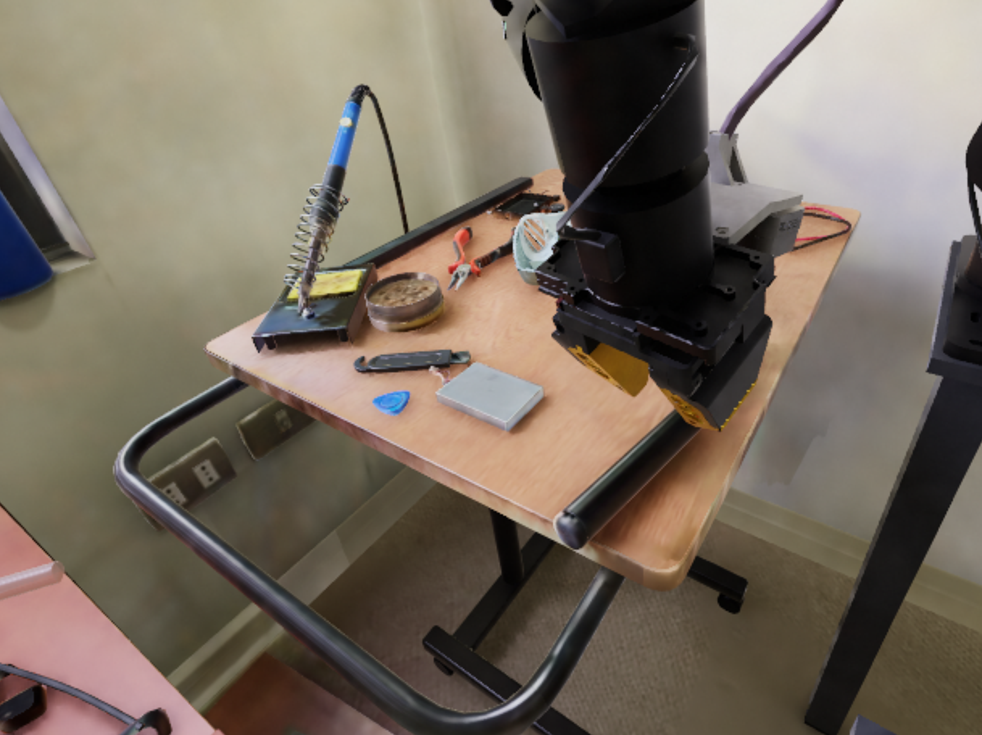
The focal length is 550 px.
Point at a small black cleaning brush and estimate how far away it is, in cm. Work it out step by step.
Position in the image: (418, 365)
Edges: (353, 365), (470, 356)
Span in pixels = √((470 − 353)² + (365 − 356)²) = 117 px
Physical span ≈ 8.6 cm
Depth = focal length × physical span / span in pixels = 550 × 8.6 / 117 = 40.4 cm
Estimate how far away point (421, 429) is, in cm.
35.0
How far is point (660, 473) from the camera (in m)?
0.309
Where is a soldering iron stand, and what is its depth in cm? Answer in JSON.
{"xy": [318, 313], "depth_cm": 44.7}
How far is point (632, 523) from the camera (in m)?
0.282
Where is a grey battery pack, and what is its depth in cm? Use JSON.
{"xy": [460, 394], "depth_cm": 36.4}
